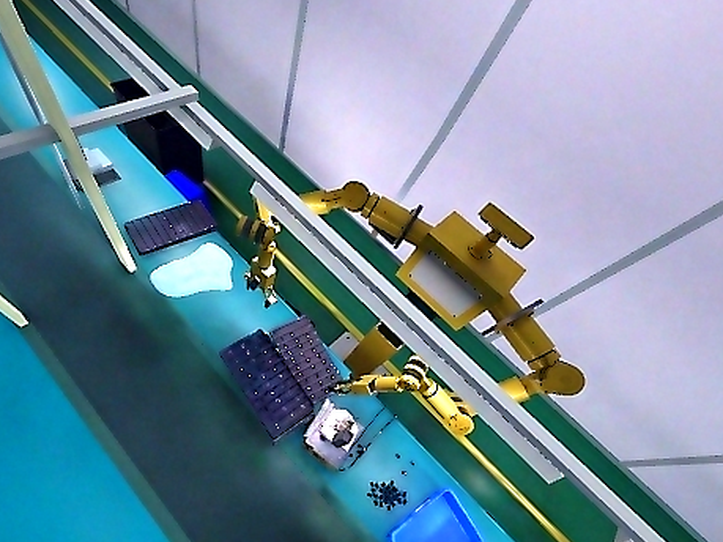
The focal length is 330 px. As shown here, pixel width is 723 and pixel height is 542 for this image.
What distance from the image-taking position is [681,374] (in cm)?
203.7

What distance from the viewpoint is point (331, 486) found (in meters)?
1.146

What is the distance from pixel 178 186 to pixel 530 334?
205.5cm

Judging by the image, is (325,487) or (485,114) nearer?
(325,487)

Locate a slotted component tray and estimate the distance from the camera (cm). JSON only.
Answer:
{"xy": [301, 328], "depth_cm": 145.0}

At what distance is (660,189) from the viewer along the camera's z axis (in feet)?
5.699

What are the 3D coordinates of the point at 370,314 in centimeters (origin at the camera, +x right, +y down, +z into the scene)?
(3.3, 35.2, 253.4)

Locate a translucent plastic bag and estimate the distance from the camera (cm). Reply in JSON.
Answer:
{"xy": [191, 274], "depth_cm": 137.6}

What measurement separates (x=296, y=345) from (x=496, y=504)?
1731 mm

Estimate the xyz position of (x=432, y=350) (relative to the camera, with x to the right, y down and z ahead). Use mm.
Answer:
(176, 224, 915)

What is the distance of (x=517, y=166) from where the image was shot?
2036 millimetres

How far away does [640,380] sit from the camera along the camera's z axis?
2.185 m

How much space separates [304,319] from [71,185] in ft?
3.713

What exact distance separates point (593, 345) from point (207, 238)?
235.9cm

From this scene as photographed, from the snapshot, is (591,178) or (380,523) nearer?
(380,523)

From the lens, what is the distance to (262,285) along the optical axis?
3.732ft

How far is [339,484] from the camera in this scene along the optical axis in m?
1.159

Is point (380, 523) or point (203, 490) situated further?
point (380, 523)

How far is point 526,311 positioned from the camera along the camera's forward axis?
110.7cm

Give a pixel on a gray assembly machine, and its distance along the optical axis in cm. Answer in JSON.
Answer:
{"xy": [320, 441], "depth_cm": 115.0}
